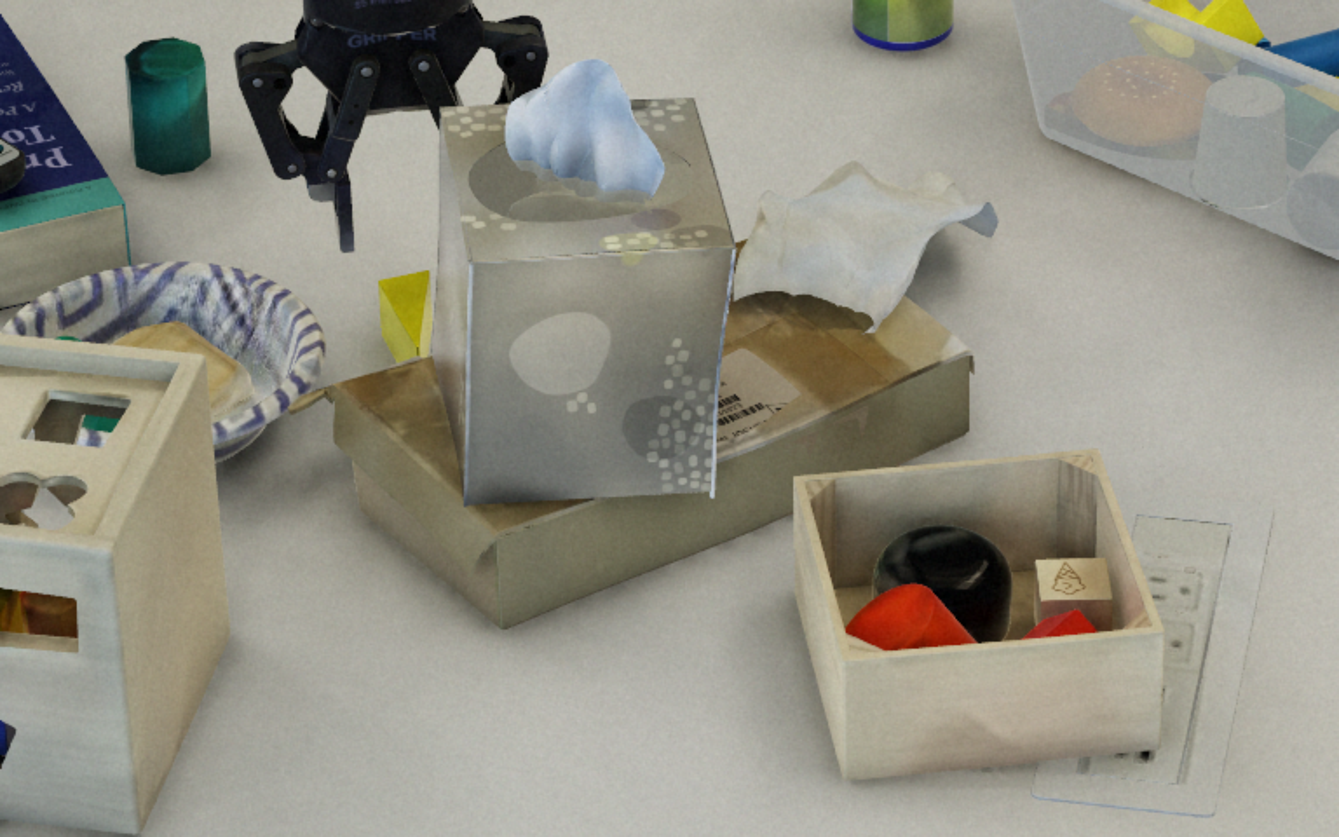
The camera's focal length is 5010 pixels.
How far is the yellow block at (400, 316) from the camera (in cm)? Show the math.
Real span ≈ 2.4 cm
Edges: (380, 318), (432, 315)
Span in pixels = sqrt((432 - 380)^2 + (318 - 315)^2) = 52 px
Depth = focal length * real span / span in pixels = 5010 * 2.4 / 52 = 231.2 cm
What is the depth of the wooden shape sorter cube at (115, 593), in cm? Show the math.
Real span ≈ 19.9 cm
Edges: (115, 345), (115, 831)
Span in pixels = 831 - 345 = 486 px
Depth = focal length * real span / span in pixels = 5010 * 19.9 / 486 = 205.1 cm
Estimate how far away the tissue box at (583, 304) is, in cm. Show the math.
Real span ≈ 19.1 cm
Edges: (576, 498), (592, 59)
Span in pixels = sqrt((592 - 576)^2 + (498 - 59)^2) = 439 px
Depth = focal length * real span / span in pixels = 5010 * 19.1 / 439 = 218.0 cm
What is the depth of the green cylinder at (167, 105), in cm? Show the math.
Real span ≈ 6.6 cm
Edges: (163, 38), (172, 174)
Span in pixels = sqrt((172 - 163)^2 + (174 - 38)^2) = 136 px
Depth = focal length * real span / span in pixels = 5010 * 6.6 / 136 = 243.1 cm
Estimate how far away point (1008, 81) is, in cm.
250.0
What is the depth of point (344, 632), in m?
2.13
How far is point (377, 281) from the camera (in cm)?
235.8
